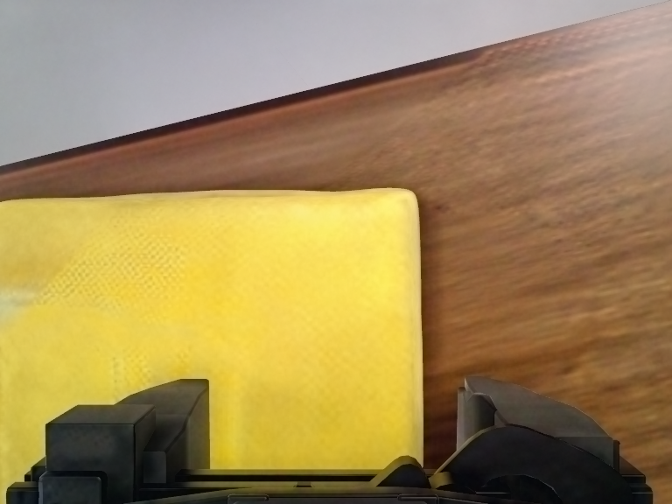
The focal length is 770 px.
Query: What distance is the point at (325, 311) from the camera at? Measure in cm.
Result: The point at (325, 311) sits about 17.2 centimeters away.
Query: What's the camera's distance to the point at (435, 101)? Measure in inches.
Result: 6.9 inches or so.
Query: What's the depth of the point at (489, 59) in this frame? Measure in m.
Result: 0.173 meters, roughly.
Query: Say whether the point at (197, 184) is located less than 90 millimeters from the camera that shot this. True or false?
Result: False.
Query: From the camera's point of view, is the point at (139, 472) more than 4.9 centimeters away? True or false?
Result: True.
